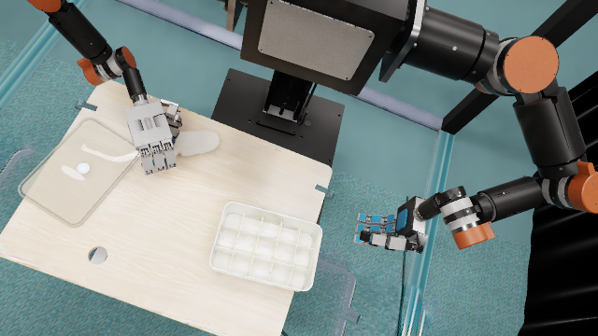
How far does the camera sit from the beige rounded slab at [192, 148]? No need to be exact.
139 cm
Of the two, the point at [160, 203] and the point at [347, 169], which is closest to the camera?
the point at [160, 203]
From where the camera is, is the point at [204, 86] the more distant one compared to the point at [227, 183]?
yes
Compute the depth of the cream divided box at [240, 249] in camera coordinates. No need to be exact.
131 cm
